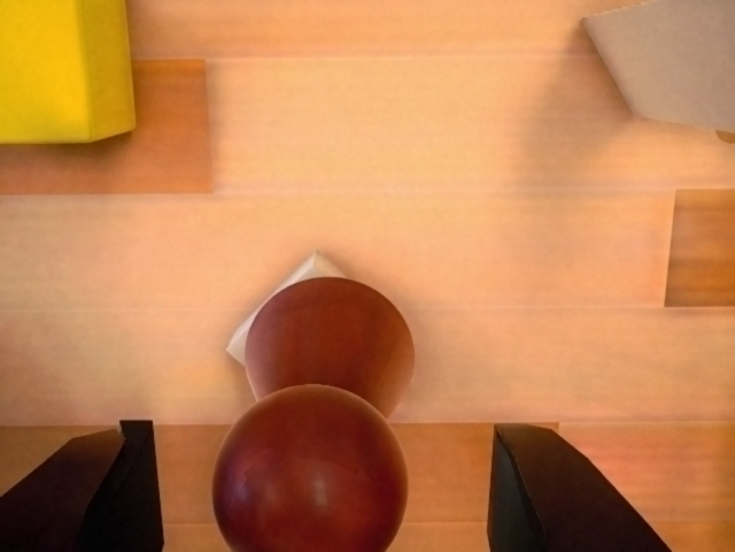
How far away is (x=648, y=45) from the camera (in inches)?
5.45

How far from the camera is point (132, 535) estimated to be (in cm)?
10.8

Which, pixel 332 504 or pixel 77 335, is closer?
pixel 332 504

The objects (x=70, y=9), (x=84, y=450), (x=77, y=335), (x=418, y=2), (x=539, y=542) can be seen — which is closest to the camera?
(x=539, y=542)

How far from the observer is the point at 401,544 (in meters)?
0.205

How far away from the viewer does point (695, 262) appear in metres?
0.183

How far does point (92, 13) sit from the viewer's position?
0.482ft

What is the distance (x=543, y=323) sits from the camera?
188mm

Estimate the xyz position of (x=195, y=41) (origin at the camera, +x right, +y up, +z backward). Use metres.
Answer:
(-0.038, 0.052, -0.170)

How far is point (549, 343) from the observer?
18.9 cm

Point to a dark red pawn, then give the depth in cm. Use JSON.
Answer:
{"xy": [341, 335], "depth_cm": 15.0}

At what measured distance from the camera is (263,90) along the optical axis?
0.173m

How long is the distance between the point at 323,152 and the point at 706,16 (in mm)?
90

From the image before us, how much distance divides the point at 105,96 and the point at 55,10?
0.019 meters

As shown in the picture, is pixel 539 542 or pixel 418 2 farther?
pixel 418 2

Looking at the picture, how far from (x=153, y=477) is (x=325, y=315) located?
0.050m

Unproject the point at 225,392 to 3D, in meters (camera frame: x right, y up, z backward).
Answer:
(-0.036, -0.030, -0.193)

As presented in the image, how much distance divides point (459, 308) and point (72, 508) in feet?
0.364
